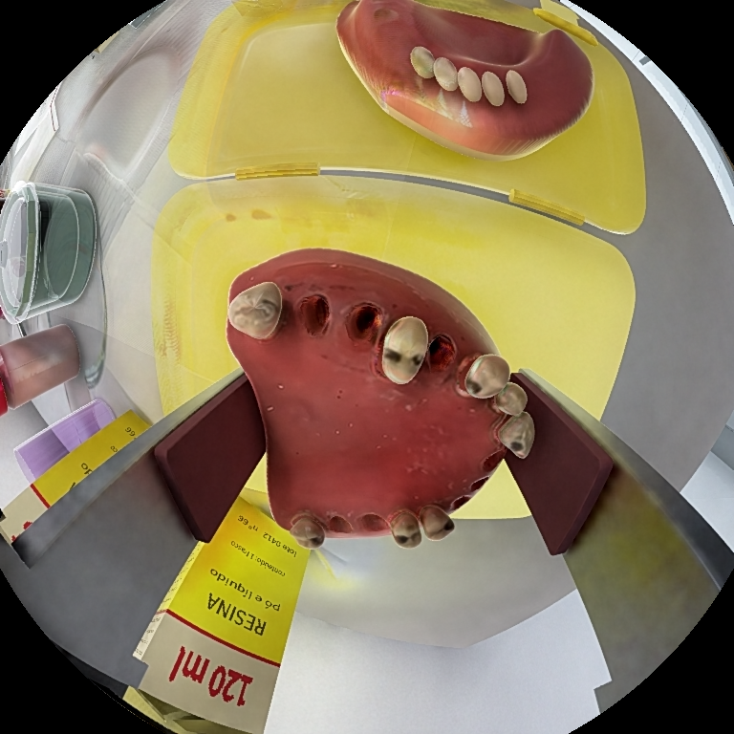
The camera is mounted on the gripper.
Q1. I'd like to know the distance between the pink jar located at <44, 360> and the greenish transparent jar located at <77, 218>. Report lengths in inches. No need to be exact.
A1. The distance is about 3 in.

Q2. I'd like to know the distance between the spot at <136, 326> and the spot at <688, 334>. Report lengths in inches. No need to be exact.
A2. The distance is about 11 in.

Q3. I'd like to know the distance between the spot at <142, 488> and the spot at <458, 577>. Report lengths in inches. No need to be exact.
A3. The distance is about 8 in.

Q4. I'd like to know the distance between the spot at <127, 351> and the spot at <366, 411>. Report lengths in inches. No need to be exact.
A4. The distance is about 5 in.

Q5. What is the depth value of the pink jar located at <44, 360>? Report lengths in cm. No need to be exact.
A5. 9 cm or so.

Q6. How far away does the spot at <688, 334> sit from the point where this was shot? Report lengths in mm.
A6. Depth: 86 mm.

